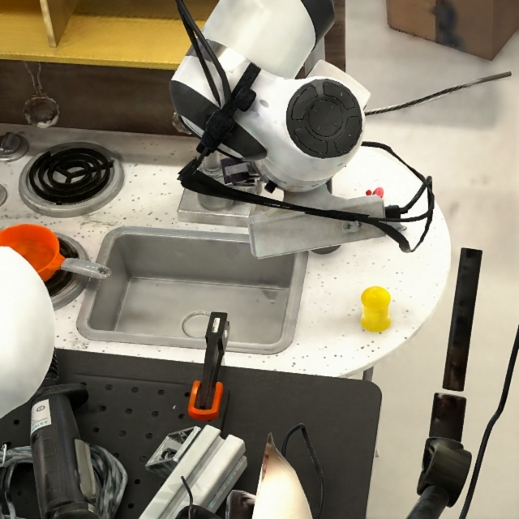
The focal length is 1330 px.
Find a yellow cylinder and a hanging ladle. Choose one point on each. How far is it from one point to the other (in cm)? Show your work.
Yellow cylinder: at (379, 310), depth: about 148.4 cm
Hanging ladle: at (43, 106), depth: about 170.0 cm
Gap across the image: about 48.1 cm
Depth gap = 170.0 - 148.4 = 21.6 cm
Straight-line distance = sqrt(gap across the image^2 + depth gap^2) = sqrt(48.1^2 + 21.6^2) = 52.7 cm
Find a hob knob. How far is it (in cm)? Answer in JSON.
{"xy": [7, 144], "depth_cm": 174.9}
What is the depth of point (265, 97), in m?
1.154
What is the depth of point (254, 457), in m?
1.206
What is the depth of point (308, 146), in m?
1.144
